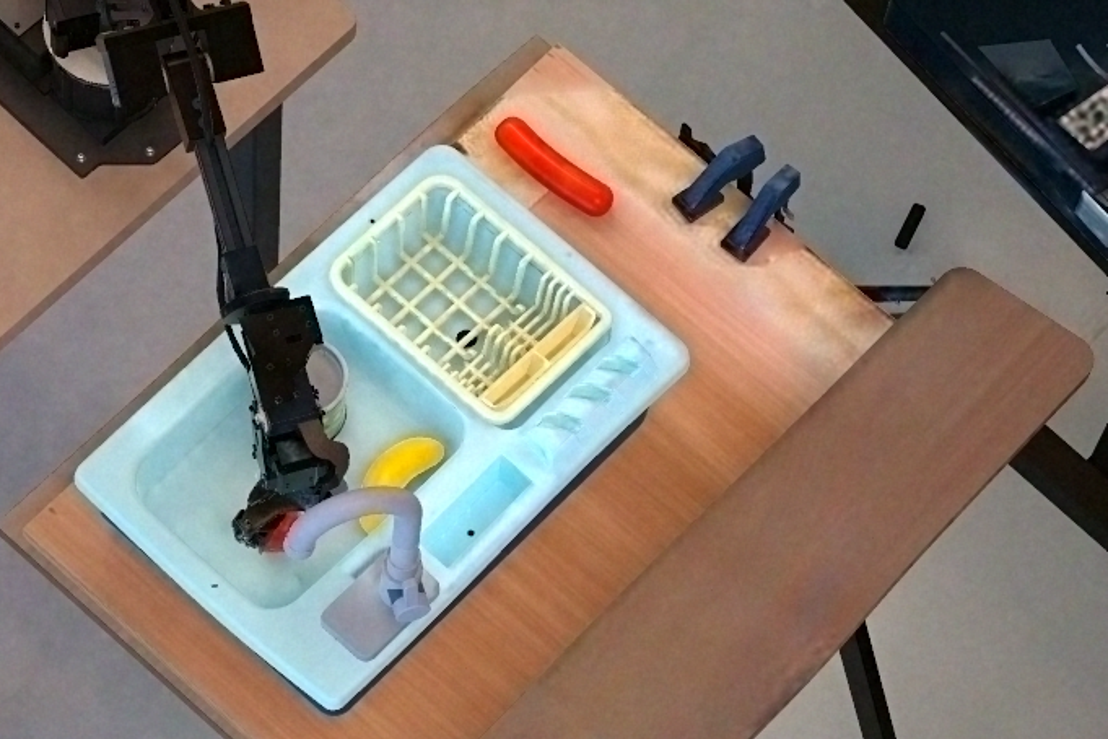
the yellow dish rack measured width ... 0.2m
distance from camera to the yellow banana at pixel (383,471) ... 2.6m
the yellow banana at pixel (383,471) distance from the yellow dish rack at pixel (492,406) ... 0.1m
